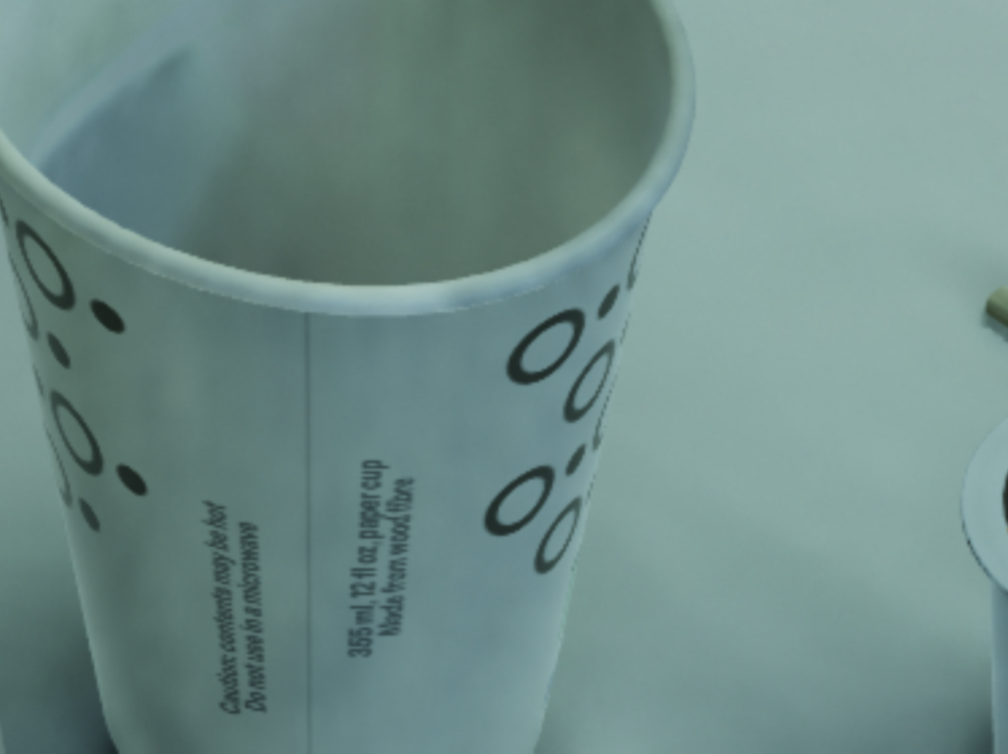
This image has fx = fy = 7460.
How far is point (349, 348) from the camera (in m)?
0.901
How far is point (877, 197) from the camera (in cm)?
108.2
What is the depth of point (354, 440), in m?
0.914
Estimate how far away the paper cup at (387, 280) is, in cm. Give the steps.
Real size ~ 7.7 cm
Endpoints: (14, 280), (635, 280)
Apparent size = 635 - 14 = 621 px
Distance from the camera = focal length * real size / apparent size = 7460 * 7.7 / 621 = 92.5 cm
